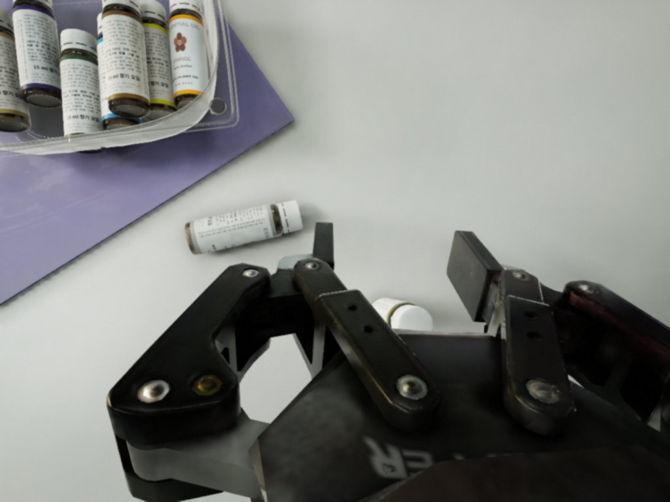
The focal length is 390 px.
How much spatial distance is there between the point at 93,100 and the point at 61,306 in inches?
5.56

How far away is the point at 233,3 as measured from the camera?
0.30 metres

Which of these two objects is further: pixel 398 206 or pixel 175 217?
pixel 398 206

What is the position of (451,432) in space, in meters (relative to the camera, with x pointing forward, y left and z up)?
(0.073, -0.022, -0.034)

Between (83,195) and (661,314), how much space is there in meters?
0.46

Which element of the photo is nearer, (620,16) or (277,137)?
(277,137)

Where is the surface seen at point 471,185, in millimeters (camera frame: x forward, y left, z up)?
(313, -109, 52)

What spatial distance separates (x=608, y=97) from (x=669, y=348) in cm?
32.0

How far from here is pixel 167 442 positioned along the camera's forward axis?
74mm

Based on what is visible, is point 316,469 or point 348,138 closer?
point 316,469

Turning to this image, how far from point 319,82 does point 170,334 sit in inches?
10.36

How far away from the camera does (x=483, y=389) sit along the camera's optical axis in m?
0.08

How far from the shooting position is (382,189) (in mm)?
304

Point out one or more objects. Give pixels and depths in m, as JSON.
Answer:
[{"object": "white bottle", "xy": [131, 42], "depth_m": 0.243}]

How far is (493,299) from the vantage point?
0.13 m

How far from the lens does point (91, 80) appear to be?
26.0cm

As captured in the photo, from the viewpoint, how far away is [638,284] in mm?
324

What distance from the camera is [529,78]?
32.5 centimetres
